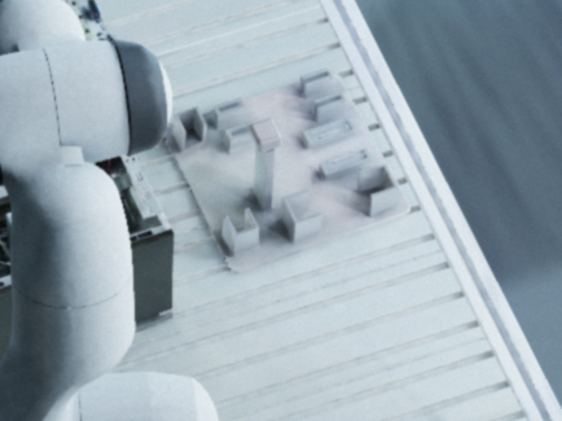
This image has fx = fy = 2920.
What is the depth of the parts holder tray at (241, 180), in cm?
341.7
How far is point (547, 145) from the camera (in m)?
4.300
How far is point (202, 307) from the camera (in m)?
3.251
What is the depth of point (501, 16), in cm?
443.6
